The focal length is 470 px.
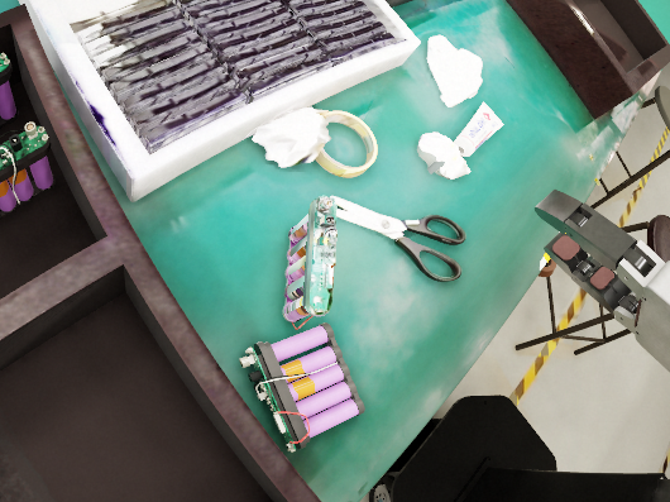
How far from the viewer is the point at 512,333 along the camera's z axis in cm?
160.2

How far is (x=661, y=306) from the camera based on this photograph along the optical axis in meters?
0.371

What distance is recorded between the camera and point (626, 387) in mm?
1795

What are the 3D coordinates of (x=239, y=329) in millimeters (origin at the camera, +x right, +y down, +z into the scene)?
(-98, 80, 473)

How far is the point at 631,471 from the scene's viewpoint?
1.670m

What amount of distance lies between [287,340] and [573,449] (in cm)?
160.9

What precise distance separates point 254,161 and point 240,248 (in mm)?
108

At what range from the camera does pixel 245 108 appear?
1.602 ft

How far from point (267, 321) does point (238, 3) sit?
1.324 ft

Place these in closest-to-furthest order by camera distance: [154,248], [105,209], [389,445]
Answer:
[105,209], [154,248], [389,445]

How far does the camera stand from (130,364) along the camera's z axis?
40.0cm

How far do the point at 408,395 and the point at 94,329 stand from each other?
34.7 centimetres

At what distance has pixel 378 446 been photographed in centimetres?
49.1

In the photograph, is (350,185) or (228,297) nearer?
(228,297)

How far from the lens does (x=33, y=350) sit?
36.6 centimetres

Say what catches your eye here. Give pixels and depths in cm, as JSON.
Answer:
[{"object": "black-handled scissors", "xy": [383, 225], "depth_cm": 57.0}, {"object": "pale yellow tape roll", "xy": [340, 170], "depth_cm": 56.4}, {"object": "dark box", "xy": [620, 28], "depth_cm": 114.1}, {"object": "purple battery pack", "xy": [264, 362], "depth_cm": 45.2}]

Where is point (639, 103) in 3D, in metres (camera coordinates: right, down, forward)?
(0.815, -0.406, 1.053)

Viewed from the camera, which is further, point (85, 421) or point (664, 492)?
point (664, 492)
